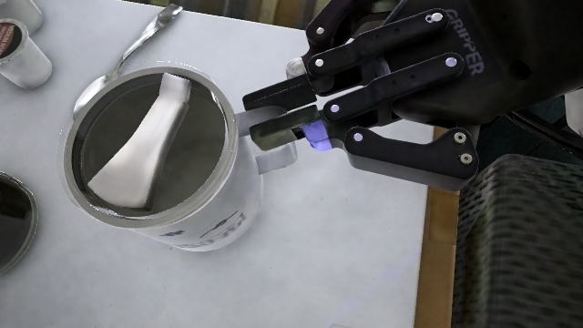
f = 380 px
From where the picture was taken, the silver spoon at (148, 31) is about 37.8cm away.
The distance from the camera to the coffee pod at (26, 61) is 34.0cm.
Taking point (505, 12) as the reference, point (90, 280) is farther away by 13.5cm.
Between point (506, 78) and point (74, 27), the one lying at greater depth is point (74, 27).
